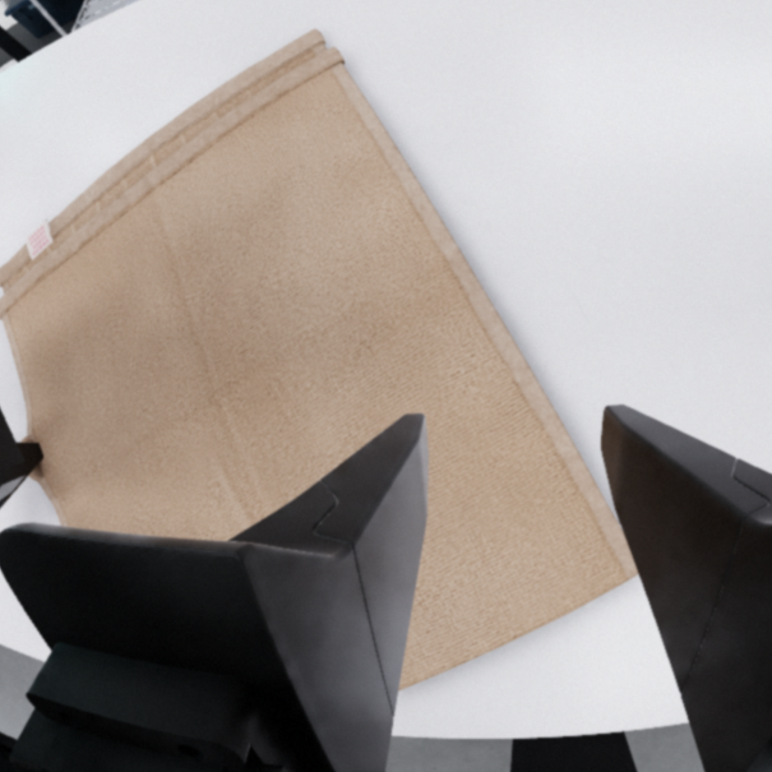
Which is closer to your fingertips, the surface at 126,458 or the surface at 593,156?
A) the surface at 593,156 B) the surface at 126,458
Answer: A) the surface at 593,156
From the wrist camera, does the surface at 523,512 show up left or right of the gripper?
A) right B) left
Answer: A) right
What's the image-vertical offset of the surface at 523,512 from the gripper's line in the wrist camera?
A) 114 millimeters up B) 114 millimeters down
Answer: B) 114 millimeters down
